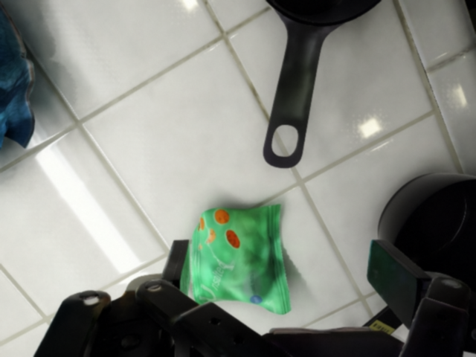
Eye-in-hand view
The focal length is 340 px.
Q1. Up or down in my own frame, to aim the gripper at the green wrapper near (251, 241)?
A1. It's down in the gripper's frame.

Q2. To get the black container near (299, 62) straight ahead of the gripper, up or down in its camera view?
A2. Up, in the camera frame.

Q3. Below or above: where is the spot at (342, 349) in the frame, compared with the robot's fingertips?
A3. In the frame, the spot at (342, 349) is below the robot's fingertips.

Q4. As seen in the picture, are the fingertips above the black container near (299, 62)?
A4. No.

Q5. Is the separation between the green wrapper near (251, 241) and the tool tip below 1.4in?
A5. No

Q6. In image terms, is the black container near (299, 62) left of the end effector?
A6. No

